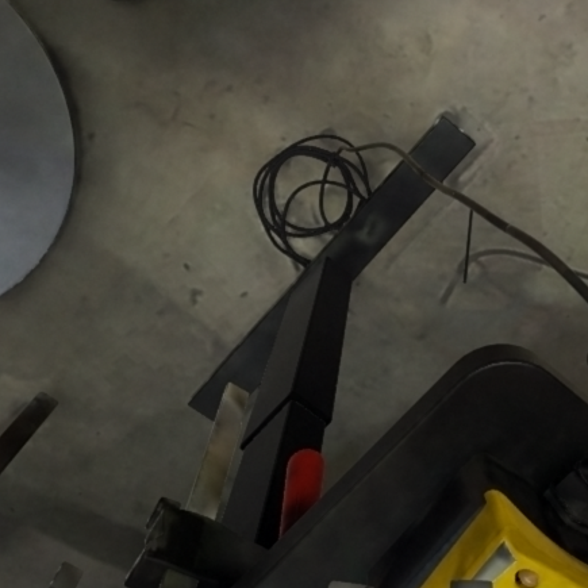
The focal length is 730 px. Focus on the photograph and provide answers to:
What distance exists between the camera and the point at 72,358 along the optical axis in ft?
4.211

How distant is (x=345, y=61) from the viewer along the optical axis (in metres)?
1.022

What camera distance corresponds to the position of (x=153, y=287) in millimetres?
1213

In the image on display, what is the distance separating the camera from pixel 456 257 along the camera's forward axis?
3.677ft

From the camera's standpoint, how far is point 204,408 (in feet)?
3.972

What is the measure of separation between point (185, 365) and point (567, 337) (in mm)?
618

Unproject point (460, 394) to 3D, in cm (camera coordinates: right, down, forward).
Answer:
(6.8, 4.0, 29.5)

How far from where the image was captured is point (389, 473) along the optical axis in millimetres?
315

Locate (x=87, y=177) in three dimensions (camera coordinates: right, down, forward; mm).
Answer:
(-294, -180, 1153)

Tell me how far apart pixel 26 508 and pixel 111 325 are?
380mm

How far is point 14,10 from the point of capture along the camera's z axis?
1.056m

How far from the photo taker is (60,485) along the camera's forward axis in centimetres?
138.7

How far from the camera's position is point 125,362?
1275 millimetres

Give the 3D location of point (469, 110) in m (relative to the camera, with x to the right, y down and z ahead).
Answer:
(0.258, -0.272, 1.022)
